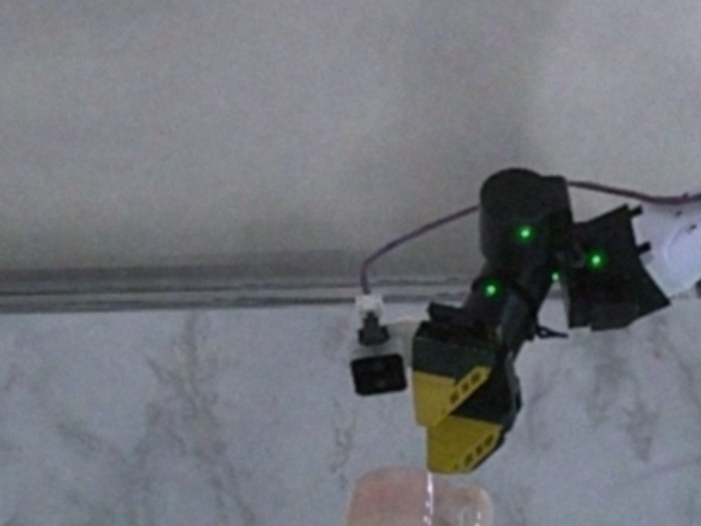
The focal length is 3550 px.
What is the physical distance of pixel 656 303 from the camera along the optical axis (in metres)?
2.738

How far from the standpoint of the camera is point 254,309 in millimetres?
3106

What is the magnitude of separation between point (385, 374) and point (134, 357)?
16.01 inches

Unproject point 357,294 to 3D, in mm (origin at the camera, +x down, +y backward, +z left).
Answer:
(28, -3150, -6)

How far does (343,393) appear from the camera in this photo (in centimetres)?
305.0

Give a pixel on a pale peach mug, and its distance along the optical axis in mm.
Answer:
[421,502], 2597 mm

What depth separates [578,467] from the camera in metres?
3.013

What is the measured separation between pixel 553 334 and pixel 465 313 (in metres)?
0.079

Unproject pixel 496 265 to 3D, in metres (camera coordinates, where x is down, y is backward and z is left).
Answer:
(0.002, -2.701, -0.111)

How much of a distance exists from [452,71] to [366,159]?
0.412 feet

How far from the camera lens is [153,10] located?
2.948 m

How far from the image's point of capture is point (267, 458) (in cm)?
299.6

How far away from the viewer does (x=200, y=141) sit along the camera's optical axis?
3.071 metres

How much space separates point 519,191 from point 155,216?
54.8 centimetres

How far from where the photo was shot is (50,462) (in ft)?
9.767
